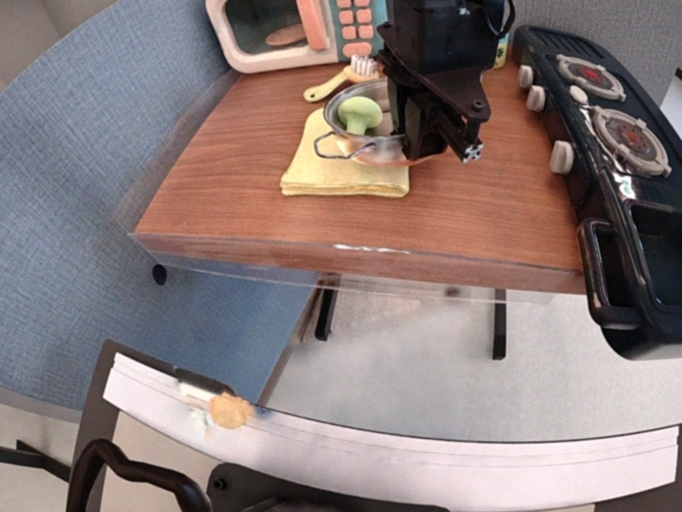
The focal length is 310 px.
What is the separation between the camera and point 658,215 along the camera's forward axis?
0.142m

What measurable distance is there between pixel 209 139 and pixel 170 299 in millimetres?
275

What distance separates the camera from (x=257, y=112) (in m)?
0.336

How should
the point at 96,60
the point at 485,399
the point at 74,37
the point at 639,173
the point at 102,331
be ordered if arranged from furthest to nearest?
the point at 485,399
the point at 102,331
the point at 96,60
the point at 74,37
the point at 639,173

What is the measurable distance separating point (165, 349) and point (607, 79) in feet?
2.425

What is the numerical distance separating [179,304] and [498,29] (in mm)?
542

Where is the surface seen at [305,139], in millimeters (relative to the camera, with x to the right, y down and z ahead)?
(-33, -107, 274)

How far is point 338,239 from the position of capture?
222 millimetres

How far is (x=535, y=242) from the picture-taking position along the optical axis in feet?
0.635

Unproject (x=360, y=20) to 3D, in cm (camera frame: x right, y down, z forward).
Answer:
(2.4, -28.6, 30.8)

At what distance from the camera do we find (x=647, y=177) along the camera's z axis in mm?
156

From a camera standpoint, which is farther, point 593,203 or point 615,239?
point 593,203

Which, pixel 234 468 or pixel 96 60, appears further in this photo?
pixel 96 60

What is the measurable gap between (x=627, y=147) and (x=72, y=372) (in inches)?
25.85

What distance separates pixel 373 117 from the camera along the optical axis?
0.726 ft

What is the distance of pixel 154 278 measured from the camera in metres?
0.404

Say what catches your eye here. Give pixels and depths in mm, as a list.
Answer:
- black toy stove (621, 244): 135 mm
- green toy vegetable (369, 117): 220 mm
- yellow brush (364, 73): 313 mm

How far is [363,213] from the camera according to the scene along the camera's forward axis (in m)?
0.230
